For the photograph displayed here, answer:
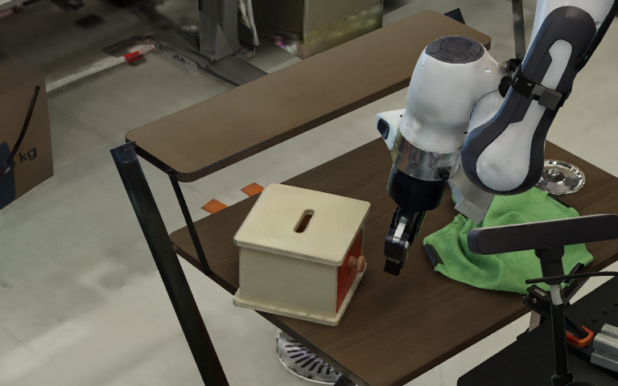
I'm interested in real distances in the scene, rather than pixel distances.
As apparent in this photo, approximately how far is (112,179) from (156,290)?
44.6cm

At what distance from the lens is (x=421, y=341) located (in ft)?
7.185

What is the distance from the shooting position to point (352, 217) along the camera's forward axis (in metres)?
2.236

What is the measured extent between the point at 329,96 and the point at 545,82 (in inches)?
24.05

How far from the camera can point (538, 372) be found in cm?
208.8

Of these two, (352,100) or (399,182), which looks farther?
(352,100)

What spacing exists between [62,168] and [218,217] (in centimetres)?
150.1

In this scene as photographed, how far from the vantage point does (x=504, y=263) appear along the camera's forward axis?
7.536 ft

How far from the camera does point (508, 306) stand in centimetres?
225.7

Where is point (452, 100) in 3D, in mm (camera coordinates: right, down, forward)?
(175, -112, 2021)

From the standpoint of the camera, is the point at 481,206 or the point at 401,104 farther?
the point at 401,104

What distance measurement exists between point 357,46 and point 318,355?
620mm

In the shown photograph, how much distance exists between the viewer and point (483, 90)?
6.670ft

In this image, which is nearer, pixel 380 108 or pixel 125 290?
pixel 125 290

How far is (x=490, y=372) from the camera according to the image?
6.844ft

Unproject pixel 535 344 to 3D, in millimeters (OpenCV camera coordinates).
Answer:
(292, 196, 2136)

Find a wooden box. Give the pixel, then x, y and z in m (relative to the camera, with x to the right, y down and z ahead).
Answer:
(286, 261), at (-0.029, 0.091, 2.185)

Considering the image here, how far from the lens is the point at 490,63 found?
2023mm
